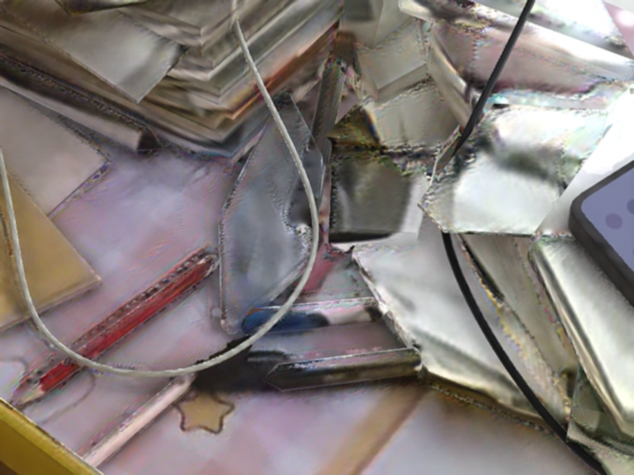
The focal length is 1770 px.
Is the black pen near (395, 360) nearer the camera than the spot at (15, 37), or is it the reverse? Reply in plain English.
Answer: The black pen near (395, 360), I think.
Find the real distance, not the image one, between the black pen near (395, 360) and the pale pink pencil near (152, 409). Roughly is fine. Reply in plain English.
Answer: Somewhere around 0.11 m.
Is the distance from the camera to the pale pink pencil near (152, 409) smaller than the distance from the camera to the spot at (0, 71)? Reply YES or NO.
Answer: YES
